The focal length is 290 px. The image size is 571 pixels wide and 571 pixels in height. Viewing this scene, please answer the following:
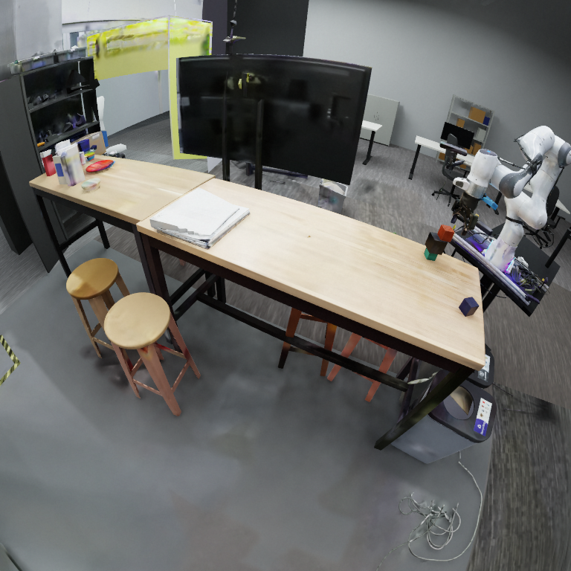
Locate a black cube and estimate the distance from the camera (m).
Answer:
(432, 246), 1.125 m

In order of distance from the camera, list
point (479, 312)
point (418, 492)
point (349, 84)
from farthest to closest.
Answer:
1. point (349, 84)
2. point (418, 492)
3. point (479, 312)

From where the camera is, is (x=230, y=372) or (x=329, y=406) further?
(x=230, y=372)

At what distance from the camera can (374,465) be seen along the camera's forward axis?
1.420 meters

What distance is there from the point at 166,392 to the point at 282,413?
0.696 meters

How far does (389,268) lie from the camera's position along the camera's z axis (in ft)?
3.644

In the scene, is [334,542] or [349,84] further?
[349,84]

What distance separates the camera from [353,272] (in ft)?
3.511

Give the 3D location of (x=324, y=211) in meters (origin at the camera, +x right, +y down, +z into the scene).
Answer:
(0.191, -0.362, 1.395)

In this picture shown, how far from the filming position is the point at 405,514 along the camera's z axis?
117.0cm

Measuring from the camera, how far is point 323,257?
1.119 meters

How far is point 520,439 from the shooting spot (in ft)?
4.781

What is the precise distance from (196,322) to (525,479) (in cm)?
270.8

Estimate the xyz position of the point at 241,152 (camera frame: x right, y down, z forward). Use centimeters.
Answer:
(-35.8, -108.0, 218.6)

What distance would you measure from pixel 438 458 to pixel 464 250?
1.159m

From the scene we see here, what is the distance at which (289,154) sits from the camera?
2.064 meters

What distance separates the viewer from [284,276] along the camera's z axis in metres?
1.016

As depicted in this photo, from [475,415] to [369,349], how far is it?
3.267 ft
